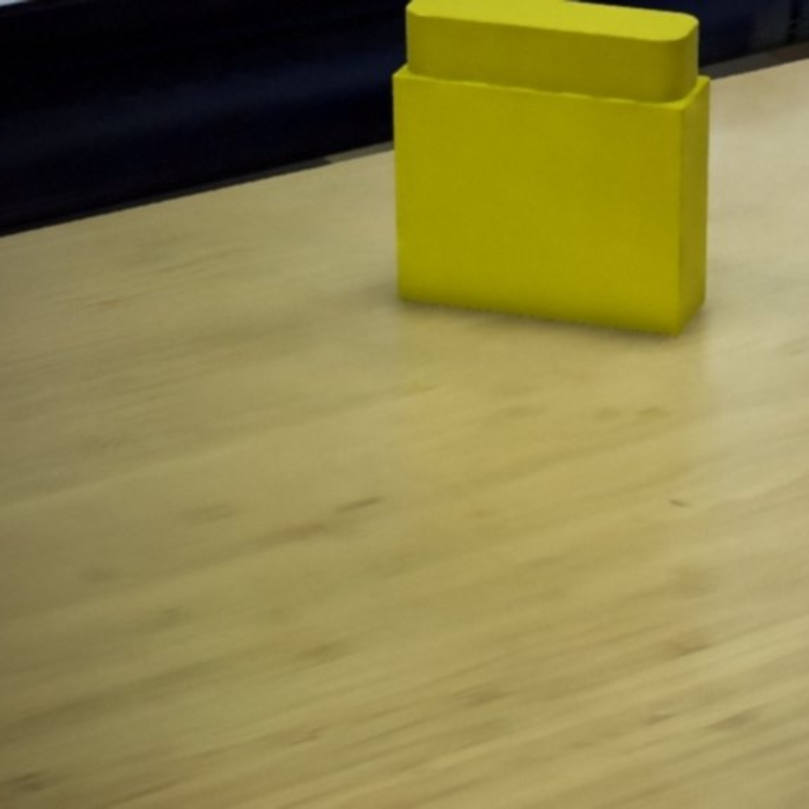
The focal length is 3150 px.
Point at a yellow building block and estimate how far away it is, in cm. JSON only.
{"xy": [489, 184], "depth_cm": 99.3}
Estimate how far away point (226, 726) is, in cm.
77.6
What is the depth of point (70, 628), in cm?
82.0
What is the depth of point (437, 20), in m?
0.977
